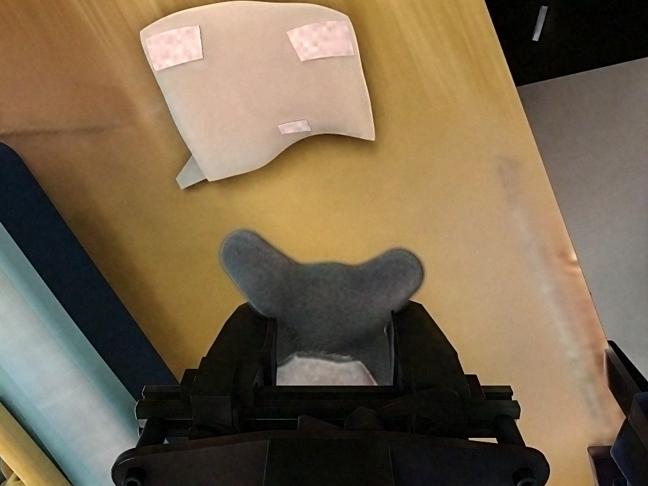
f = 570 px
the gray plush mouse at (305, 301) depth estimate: 174 mm
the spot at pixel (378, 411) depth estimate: 138 mm
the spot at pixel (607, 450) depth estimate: 281 mm
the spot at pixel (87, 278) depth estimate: 233 mm
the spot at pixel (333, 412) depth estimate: 149 mm
